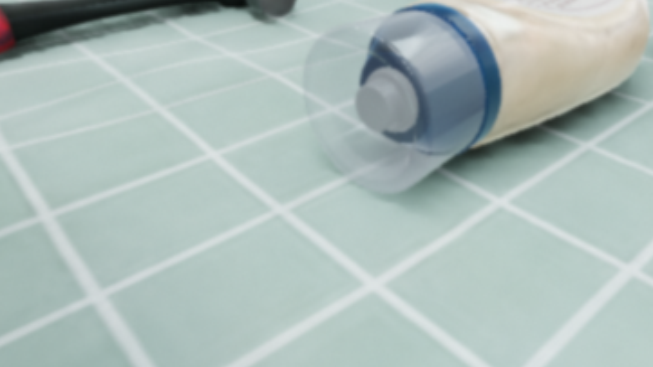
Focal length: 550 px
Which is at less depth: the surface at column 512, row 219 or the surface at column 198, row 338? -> The surface at column 198, row 338
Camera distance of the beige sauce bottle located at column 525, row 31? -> 0.152 m
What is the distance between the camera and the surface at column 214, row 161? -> 0.178 m
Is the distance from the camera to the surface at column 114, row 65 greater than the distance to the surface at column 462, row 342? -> Yes
